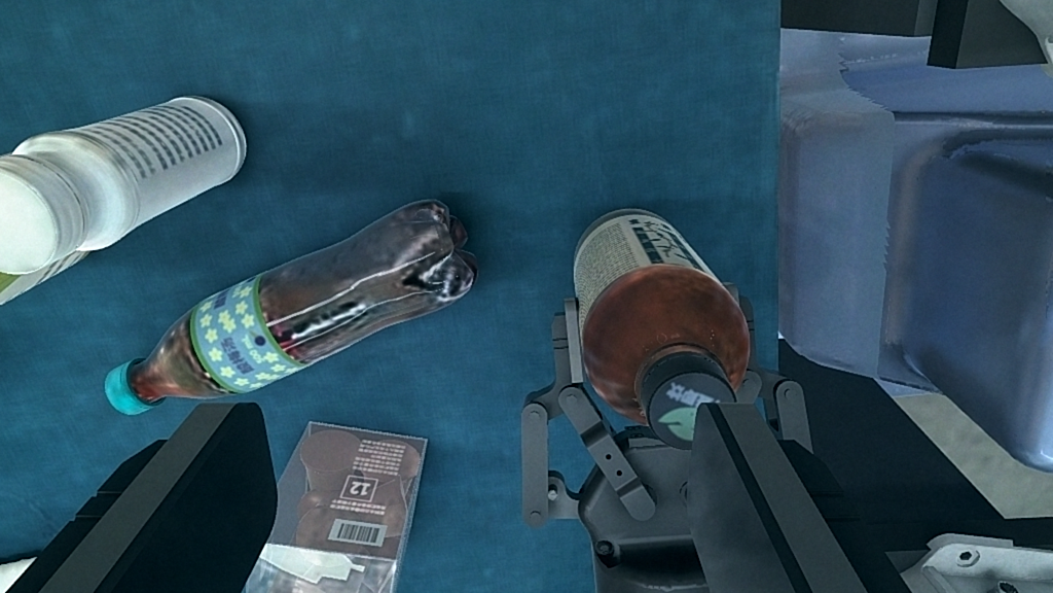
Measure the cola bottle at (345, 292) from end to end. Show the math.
Physical size ≈ 22.4 cm
Endpoints: (133, 391), (467, 236)
Size in pixels = √((467 - 133)² + (391 - 236)²) = 368 px
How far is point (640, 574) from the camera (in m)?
0.29
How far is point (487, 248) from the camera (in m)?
0.41
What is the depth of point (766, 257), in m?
0.41
